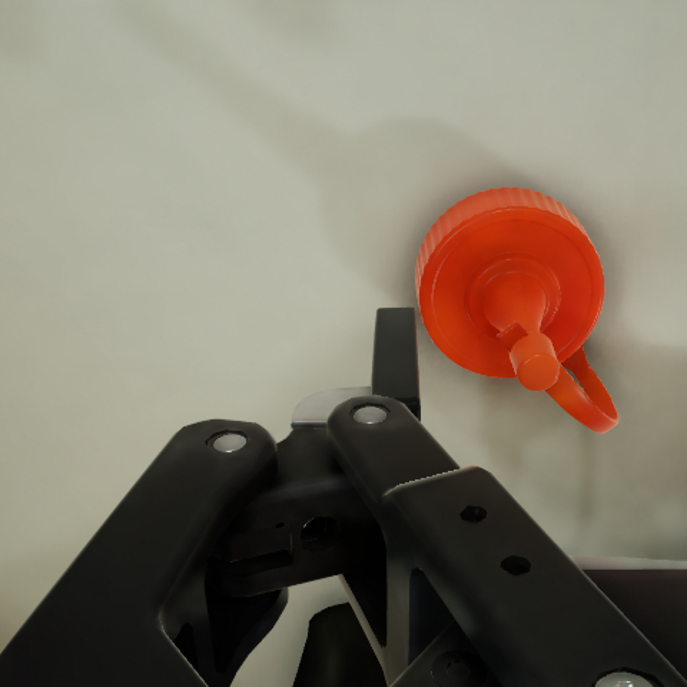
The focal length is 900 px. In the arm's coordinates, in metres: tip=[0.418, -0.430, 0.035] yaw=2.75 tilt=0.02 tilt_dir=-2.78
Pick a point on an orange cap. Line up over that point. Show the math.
Orange cap: at (513, 261)
Where the gripper would land: (541, 292)
Gap right in the image ≈ -0.006 m
Gap up in the image ≈ 0.006 m
Image right, in the arm's axes = (cos(yaw), sin(yaw)) = (cos(2.75), sin(2.75)) = (-0.924, 0.382)
Image up, in the arm's axes = (-sin(yaw), cos(yaw)) = (-0.382, -0.924)
Move = gap right × image right + gap up × image up = -0.006 × (-0.924, 0.382) + 0.006 × (-0.382, -0.924) = (0.003, -0.008) m
Target = tip + move = (0.418, -0.430) + (0.003, -0.008) = (0.421, -0.438) m
Distance to move = √(0.003² + (-0.008)²) = 0.009 m
Already lined up (within 0.02 m)? 0.009 < 0.02, so yes
